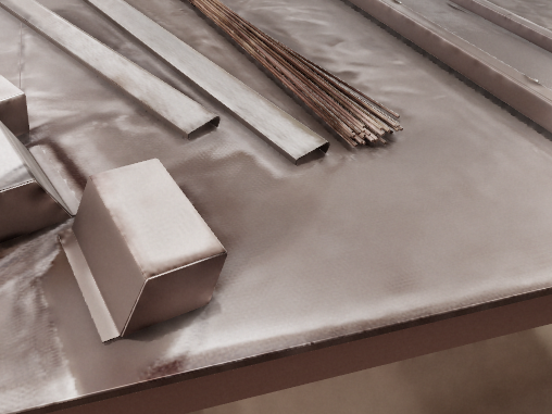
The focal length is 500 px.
(1) Is it the spot at pixel (422, 306) or the long metal bar at (187, 112) that's closer to the camera?
Solution: The spot at pixel (422, 306).
(2) Is it the spot at pixel (338, 298) or the spot at pixel (515, 55) that's closer to the camera?
Solution: The spot at pixel (338, 298).
(3) Is it the spot at pixel (132, 47) or the small metal box at (16, 202) that's closer to the camera?
Solution: The small metal box at (16, 202).
(4) Give me the range from the camera to the spot at pixel (318, 141). Use cm.
Solution: 41.1cm.
(5) Please tell me the depth of the spot at pixel (449, 150) as seen from the camera. Use cm.
Solution: 44.2cm.
(6) Let me know the depth of the spot at pixel (293, 113). Use cm.
Solution: 46.6cm.
(7) how far is the spot at pixel (515, 55) from the small metal box at (16, 202) in real life
Use cm.
Solution: 54.0cm.
